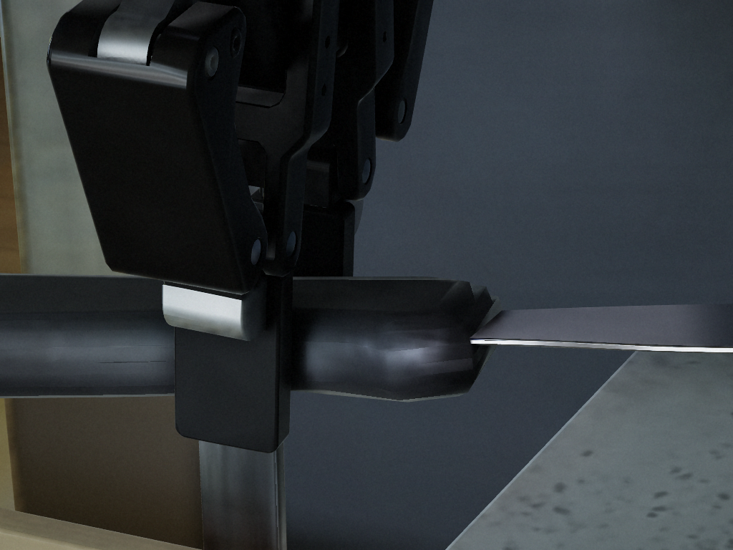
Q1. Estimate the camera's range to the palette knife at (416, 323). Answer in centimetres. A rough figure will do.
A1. 56

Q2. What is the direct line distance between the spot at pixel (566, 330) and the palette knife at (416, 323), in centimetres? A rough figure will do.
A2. 3

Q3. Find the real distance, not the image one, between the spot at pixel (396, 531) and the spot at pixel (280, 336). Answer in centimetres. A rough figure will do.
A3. 28

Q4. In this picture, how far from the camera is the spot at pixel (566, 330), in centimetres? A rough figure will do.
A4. 55

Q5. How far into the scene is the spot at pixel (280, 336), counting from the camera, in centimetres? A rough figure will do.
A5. 56

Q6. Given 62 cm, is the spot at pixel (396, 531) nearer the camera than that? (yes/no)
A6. no

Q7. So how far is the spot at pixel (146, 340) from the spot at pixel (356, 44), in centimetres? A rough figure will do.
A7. 7

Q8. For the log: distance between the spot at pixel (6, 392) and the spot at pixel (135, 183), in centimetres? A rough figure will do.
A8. 9

